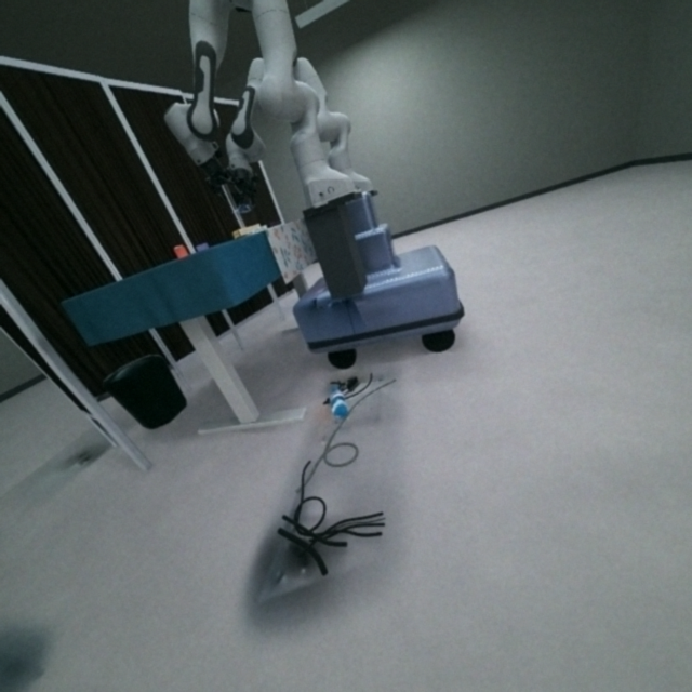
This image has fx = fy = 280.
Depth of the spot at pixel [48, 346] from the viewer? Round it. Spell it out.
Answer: ninety-seven centimetres
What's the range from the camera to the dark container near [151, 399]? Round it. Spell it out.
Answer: one hundred forty-six centimetres
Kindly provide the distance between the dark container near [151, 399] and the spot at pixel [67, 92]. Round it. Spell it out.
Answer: one hundred sixty-one centimetres
